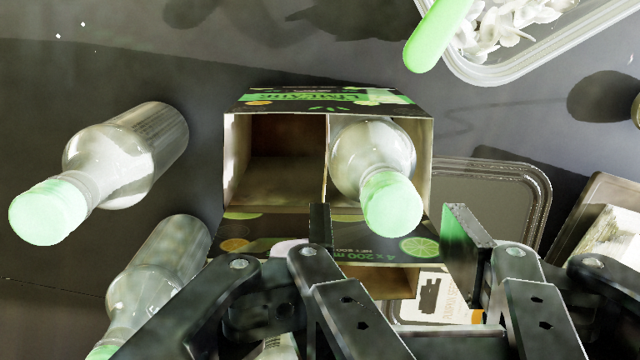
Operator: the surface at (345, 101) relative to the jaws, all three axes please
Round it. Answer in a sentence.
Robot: 1 cm to the left, 3 cm up and 11 cm forward to get there.
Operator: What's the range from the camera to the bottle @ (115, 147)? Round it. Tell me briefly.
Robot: About 24 cm.
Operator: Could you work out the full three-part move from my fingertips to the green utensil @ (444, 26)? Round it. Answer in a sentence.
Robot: Shift 5 cm to the right, 7 cm up and 11 cm forward.
